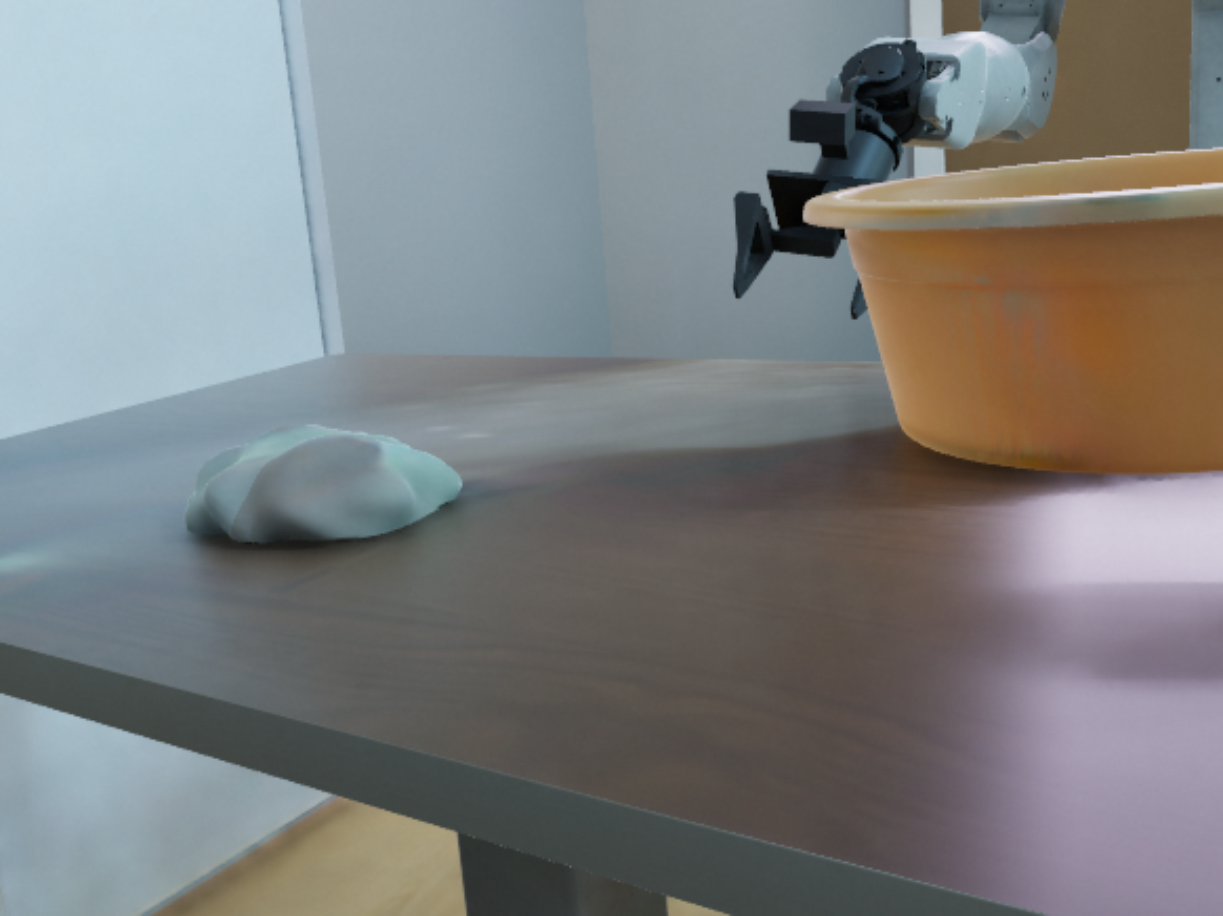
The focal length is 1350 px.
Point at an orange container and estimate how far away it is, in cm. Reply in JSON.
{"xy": [1123, 314], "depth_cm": 54.1}
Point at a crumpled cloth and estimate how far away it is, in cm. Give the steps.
Location: (284, 501)
Opposite edges: (195, 487), (459, 476)
Size in the image = √((459 - 195)² + (487 - 476)²) = 264 px
True size ≈ 12.7 cm
Depth = focal length · true size / size in the image = 1350 · 12.7 / 264 = 64.9 cm
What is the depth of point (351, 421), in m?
0.877
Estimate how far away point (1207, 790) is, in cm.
31.6
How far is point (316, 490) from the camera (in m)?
0.604
